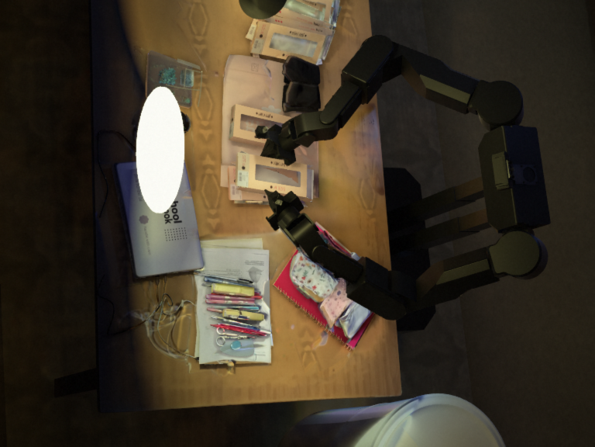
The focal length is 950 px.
Is the clear plastic case at (173,78) out past 3 m from the camera? (yes/no) No.
Does the printed paper sheets at (256,271) sit beyond the 5.5 m mark from the camera? (yes/no) No.
What depth does the camera see the cream paper sheet at (205,244) at? 2.57 m.
Report the point-to-point distance between the printed paper sheets at (256,271) and pixel (334,302). 0.23 m.
In this photo, does pixel (156,259) lie less than 6 m from the point the shot was taken from? (yes/no) Yes.
